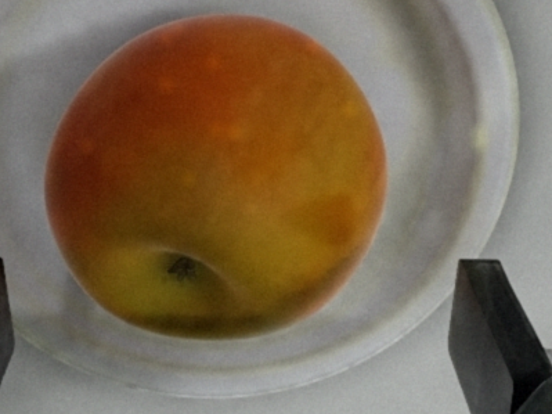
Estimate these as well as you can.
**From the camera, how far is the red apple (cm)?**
16.6

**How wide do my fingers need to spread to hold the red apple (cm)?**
7.2

